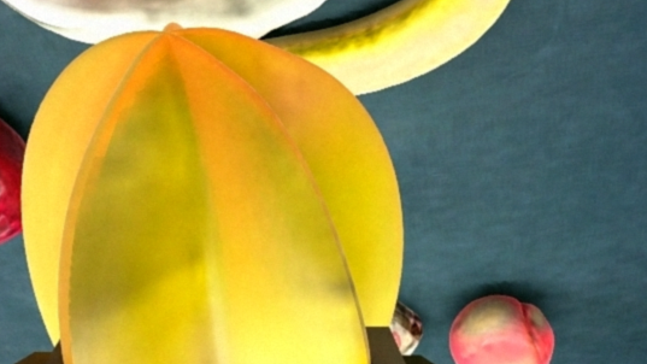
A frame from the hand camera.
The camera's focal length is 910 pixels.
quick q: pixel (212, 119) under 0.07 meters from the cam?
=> No.
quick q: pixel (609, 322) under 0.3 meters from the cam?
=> No.
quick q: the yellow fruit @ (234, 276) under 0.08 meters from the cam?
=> No.
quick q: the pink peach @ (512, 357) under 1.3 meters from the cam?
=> Yes.
